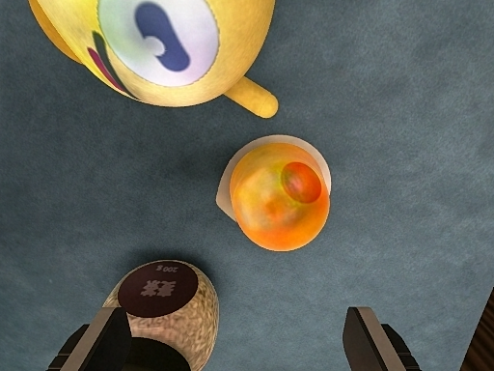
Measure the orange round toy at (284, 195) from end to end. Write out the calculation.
Real size: about 8.6 cm
Edges: (239, 150), (320, 231)
Size in pixels = sqrt((320 - 239)^2 + (231 - 150)^2) = 115 px
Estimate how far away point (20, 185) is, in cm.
21.1
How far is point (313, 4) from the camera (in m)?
0.17
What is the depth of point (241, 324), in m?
0.27
